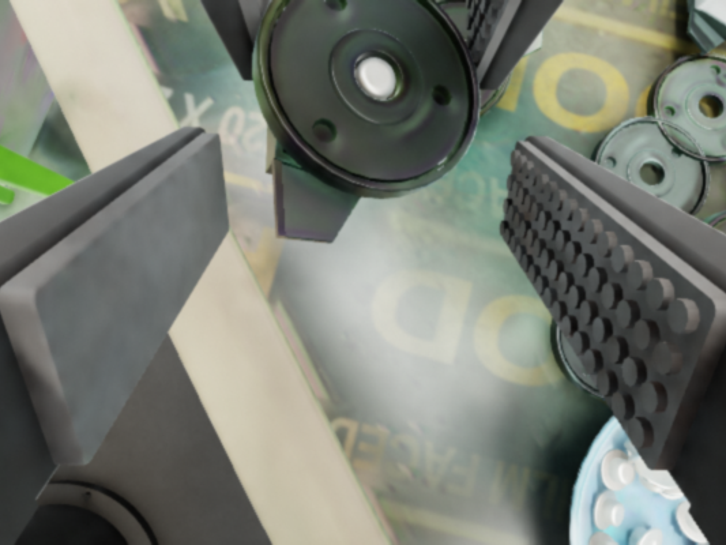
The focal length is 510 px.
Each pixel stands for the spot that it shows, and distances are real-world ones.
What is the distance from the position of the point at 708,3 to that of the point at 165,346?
0.468 meters

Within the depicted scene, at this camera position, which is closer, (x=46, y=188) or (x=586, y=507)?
(x=586, y=507)

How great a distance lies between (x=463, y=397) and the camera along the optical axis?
0.178 meters

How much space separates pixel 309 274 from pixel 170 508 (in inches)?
15.34

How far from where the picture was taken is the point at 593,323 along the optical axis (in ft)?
0.206

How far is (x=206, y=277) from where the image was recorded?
0.581 feet

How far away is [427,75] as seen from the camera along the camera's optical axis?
0.097 meters

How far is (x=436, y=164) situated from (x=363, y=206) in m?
0.092

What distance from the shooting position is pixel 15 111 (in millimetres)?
656

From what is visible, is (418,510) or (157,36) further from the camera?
(157,36)

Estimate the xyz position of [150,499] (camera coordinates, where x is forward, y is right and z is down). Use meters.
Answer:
(0.468, -0.194, 0.207)

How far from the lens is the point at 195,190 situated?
0.274 feet

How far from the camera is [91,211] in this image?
5.8 centimetres

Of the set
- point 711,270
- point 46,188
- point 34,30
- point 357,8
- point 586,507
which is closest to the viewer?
point 711,270

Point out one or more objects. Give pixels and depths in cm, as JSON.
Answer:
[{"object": "silver insert", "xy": [601, 514], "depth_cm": 16.1}, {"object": "round cover", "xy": [674, 106], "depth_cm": 19.0}]

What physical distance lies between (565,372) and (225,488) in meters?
0.391

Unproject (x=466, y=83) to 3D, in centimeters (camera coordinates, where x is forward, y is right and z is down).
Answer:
(10.0, 2.1, -3.7)

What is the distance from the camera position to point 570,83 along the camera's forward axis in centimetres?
19.5
